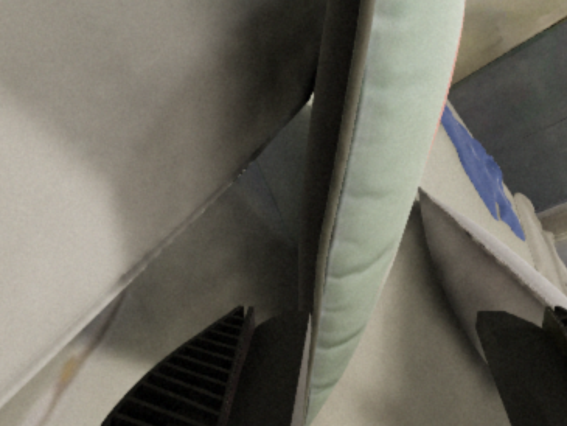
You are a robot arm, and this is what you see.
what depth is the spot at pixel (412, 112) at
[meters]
~0.177m

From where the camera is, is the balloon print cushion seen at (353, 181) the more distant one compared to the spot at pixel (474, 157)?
no

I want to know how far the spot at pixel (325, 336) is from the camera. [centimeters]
~28.1cm

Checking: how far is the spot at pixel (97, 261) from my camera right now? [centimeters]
~20.2cm

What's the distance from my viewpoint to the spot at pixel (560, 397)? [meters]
~0.085m

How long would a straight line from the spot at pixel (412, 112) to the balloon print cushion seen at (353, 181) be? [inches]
~1.8in

